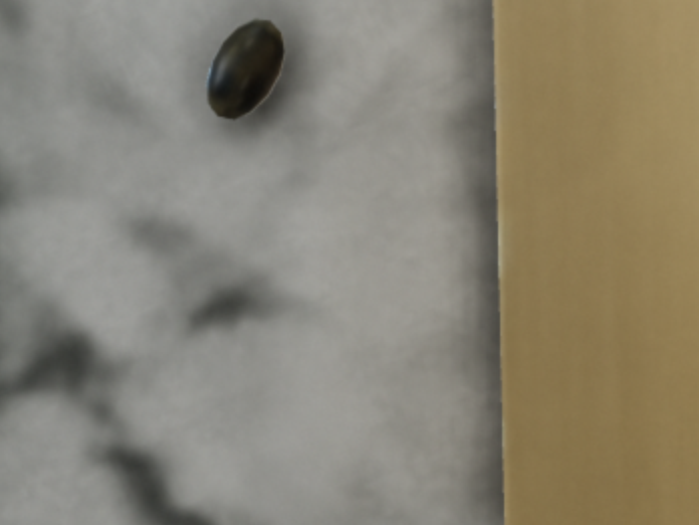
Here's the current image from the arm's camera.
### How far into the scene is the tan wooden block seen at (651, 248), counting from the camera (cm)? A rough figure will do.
13

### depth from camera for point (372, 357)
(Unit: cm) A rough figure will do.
15

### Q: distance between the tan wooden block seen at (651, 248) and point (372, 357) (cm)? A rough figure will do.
4

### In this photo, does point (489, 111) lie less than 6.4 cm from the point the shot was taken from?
No.

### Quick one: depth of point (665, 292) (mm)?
127

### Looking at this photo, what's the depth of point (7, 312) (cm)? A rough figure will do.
15

